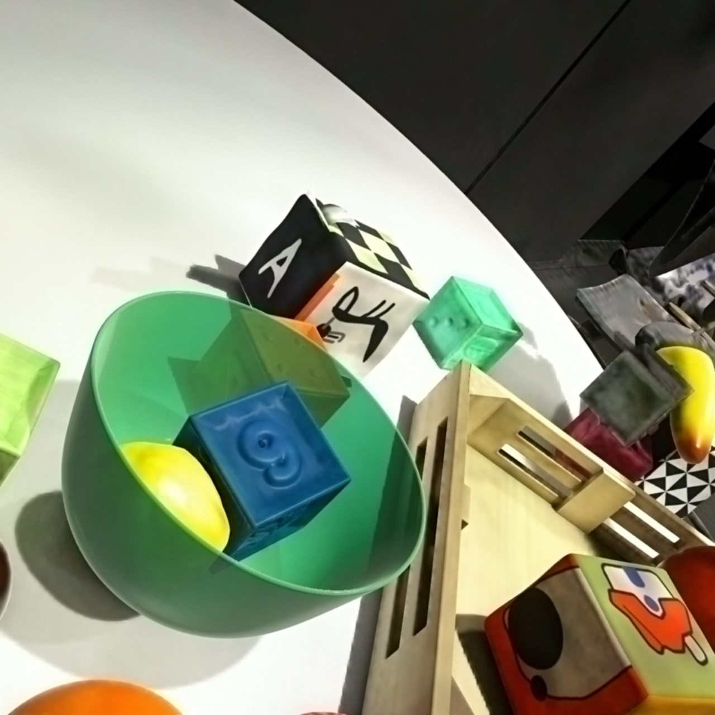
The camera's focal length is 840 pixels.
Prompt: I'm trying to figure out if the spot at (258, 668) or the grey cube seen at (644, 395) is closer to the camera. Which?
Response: the spot at (258, 668)

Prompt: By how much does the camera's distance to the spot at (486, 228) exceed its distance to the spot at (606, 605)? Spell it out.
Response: six hundred fourteen millimetres

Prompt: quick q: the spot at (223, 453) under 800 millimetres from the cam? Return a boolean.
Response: true

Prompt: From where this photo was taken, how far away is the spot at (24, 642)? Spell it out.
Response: three hundred three millimetres

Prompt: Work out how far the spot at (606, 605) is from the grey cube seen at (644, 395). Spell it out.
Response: two hundred sixty-six millimetres

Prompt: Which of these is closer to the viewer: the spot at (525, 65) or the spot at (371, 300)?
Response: the spot at (371, 300)

